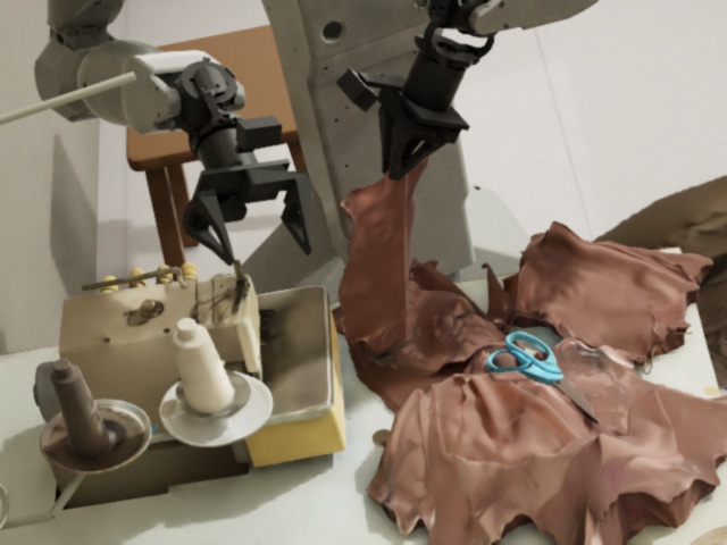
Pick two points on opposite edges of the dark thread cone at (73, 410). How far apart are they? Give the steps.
Actual size ≈ 3.5 cm
Edges: (62, 416), (94, 401)
Size in pixels = √((94 - 62)² + (416 - 401)²) = 35 px
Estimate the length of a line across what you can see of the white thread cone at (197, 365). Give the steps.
Actual size ≈ 4.3 cm
Edges: (179, 371), (220, 359)
Size in pixels = √((220 - 179)² + (371 - 359)²) = 43 px
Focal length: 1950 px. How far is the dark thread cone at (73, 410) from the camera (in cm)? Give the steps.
Depth = focal length · actual size / size in pixels = 1950 · 3.5 / 35 = 195.0 cm
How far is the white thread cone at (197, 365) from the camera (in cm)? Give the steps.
Depth = focal length · actual size / size in pixels = 1950 · 4.3 / 43 = 195.0 cm
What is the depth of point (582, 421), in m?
2.160
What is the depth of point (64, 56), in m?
2.477
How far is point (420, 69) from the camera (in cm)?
212.2
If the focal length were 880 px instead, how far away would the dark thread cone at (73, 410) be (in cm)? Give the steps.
Depth = focal length · actual size / size in pixels = 880 · 3.5 / 35 = 88.0 cm
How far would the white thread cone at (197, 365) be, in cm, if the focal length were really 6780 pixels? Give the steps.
Depth = focal length · actual size / size in pixels = 6780 · 4.3 / 43 = 678.0 cm
